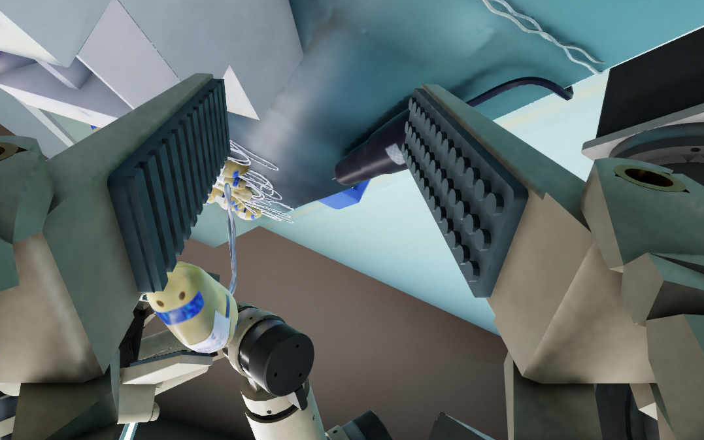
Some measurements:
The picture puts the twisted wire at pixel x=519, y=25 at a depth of 0.20 m.
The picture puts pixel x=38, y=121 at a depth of 0.97 m.
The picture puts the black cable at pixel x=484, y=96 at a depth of 0.24 m.
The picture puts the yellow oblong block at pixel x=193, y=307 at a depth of 0.18 m.
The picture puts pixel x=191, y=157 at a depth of 0.06 m.
